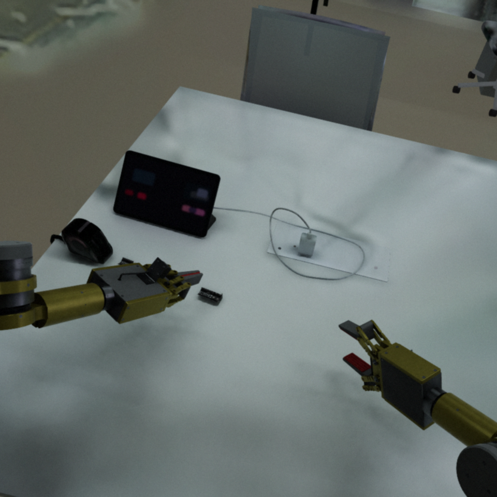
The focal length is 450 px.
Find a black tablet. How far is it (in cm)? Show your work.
Position in the image: (167, 187)
Edges: (119, 180), (213, 207)
Size in the image = √((213 − 119)² + (207 − 180)²) = 98 px
Physical size ≈ 23.0 cm
Distance = focal length × physical size ÷ size in the image = 450 × 23.0 ÷ 98 = 105.6 cm
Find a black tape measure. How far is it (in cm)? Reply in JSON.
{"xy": [77, 237], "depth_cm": 90.5}
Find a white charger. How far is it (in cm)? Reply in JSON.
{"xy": [307, 249], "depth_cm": 103.9}
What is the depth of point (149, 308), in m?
0.73
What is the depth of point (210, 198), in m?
1.03
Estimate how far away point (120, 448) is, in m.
0.72
